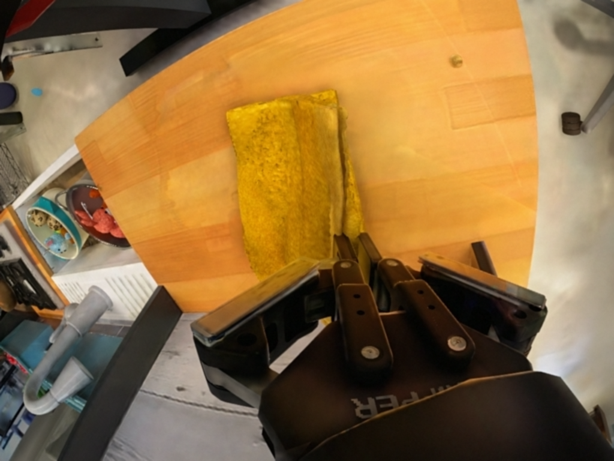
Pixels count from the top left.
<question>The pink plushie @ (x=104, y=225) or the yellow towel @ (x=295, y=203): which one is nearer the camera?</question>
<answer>yellow towel</answer>
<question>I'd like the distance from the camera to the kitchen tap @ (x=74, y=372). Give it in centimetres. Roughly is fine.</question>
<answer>24</answer>
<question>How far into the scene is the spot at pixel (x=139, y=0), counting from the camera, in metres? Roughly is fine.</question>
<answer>0.36</answer>
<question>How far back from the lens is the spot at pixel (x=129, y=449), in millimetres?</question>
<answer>194</answer>
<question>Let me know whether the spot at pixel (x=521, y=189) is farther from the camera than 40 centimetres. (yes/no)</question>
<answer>no</answer>
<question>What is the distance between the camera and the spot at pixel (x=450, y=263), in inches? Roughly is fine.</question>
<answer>5</answer>
